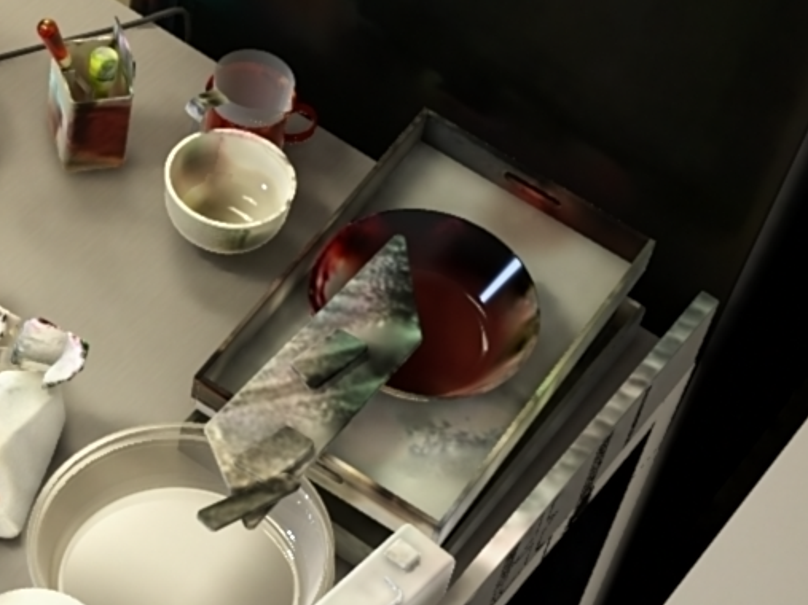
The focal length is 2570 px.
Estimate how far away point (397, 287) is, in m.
2.351
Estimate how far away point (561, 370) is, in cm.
235.7
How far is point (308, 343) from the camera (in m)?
2.305
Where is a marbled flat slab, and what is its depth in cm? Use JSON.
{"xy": [381, 338], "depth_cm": 231.8}
